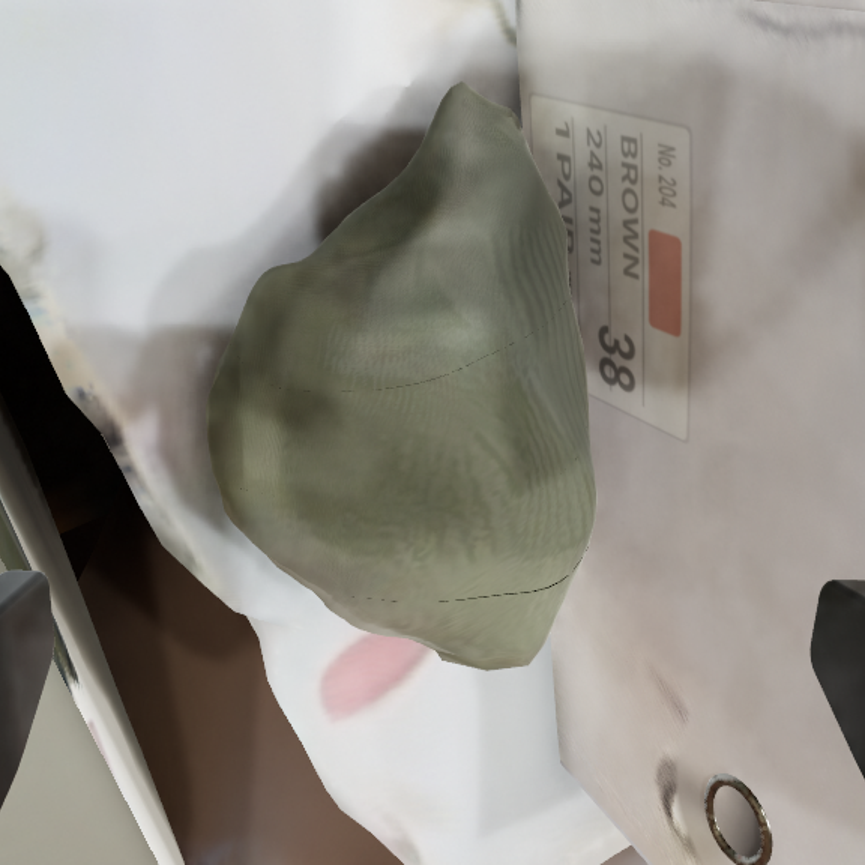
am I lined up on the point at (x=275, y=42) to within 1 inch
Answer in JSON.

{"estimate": false}

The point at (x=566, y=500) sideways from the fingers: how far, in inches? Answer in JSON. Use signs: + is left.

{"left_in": -1.2}

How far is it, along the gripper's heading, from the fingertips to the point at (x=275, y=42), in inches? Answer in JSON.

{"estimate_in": 3.9}

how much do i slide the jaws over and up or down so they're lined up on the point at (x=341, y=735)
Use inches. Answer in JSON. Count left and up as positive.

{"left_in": 0.4, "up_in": -4.1}

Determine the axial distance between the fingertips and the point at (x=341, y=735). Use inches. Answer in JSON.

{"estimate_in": 5.0}

